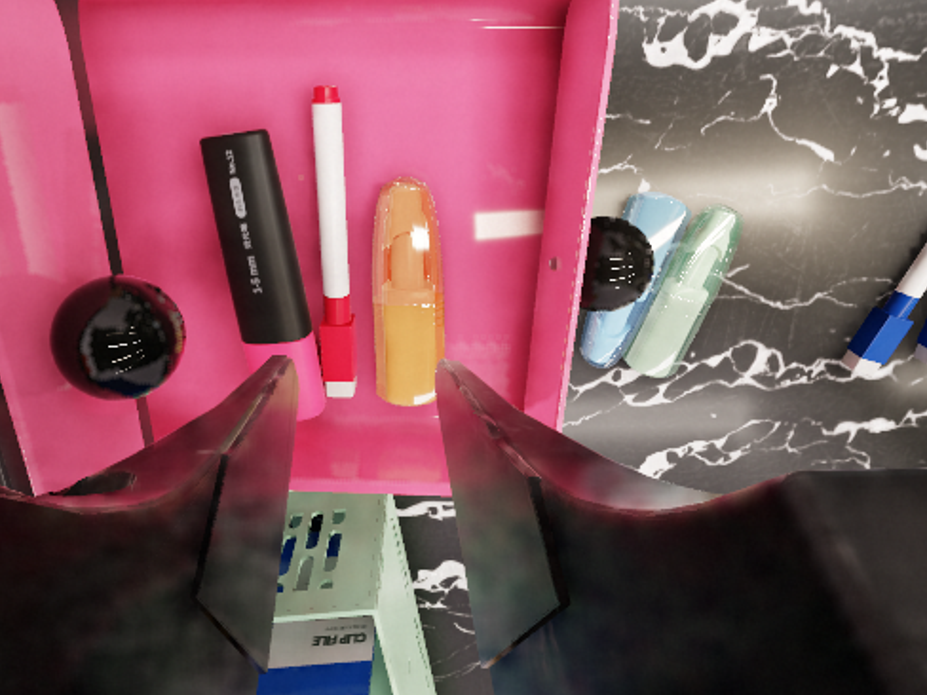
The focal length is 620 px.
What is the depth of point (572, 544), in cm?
6.8
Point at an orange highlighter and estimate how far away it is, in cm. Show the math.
Location: (399, 337)
Edge pixels: (376, 355), (444, 352)
Span in the image = sqrt((444 - 376)**2 + (355 - 352)**2) = 68 px
True span ~ 2.5 cm
Depth = focal length * true span / span in the image = 620 * 2.5 / 68 = 22.8 cm
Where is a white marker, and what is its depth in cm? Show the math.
Location: (331, 219)
Edge pixels: (325, 85), (335, 297)
Span in the image = sqrt((335 - 325)**2 + (297 - 85)**2) = 212 px
True span ~ 7.2 cm
Depth = focal length * true span / span in the image = 620 * 7.2 / 212 = 21.1 cm
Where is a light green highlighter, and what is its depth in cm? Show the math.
Location: (673, 316)
Edge pixels: (644, 373), (684, 298)
Span in the image = sqrt((684 - 644)**2 + (373 - 298)**2) = 85 px
True span ~ 4.2 cm
Depth = focal length * true span / span in the image = 620 * 4.2 / 85 = 30.6 cm
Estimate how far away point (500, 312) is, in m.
0.23
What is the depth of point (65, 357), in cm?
13.8
